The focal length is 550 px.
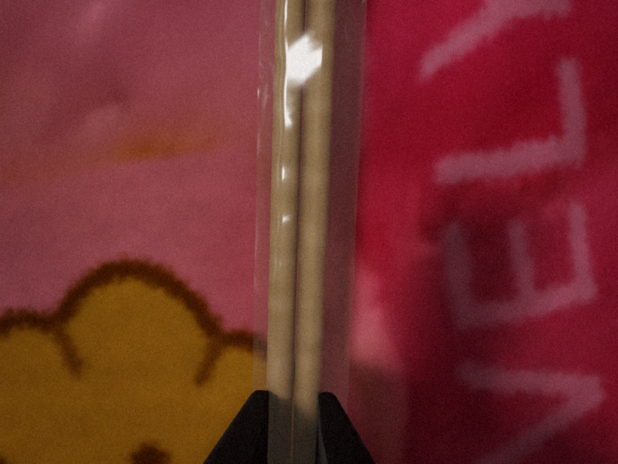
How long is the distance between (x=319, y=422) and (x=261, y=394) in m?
0.014

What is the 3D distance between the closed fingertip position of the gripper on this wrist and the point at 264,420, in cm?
1.9

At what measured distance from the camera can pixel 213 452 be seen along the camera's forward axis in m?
0.078

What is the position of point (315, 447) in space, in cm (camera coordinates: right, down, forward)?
(0.1, 4.1, 10.4)

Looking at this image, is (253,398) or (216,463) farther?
(253,398)

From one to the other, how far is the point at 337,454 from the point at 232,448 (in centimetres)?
1.5

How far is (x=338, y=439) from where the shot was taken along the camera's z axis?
0.083 metres

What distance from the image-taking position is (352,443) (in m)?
0.082

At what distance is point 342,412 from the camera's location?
0.308ft

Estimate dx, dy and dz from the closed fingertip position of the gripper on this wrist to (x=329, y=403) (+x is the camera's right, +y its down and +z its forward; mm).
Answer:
(7, -6, -10)

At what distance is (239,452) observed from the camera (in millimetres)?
78

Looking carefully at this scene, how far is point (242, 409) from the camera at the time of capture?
0.308 feet

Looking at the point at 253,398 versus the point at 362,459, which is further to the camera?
the point at 253,398

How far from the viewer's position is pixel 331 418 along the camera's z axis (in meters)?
0.091

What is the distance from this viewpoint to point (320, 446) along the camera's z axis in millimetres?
88

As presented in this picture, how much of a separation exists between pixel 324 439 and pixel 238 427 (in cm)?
1.4

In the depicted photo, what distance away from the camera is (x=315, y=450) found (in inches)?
4.08

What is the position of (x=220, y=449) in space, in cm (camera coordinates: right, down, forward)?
(-1.3, 3.2, 7.9)

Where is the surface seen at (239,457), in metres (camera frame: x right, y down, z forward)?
(-0.010, 0.032, 0.077)
